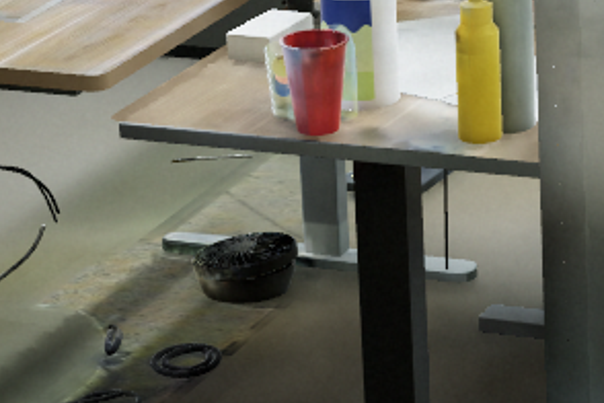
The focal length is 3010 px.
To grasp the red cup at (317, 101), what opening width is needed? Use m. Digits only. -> 0.08
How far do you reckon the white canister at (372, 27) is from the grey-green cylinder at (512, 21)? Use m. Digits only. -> 0.24
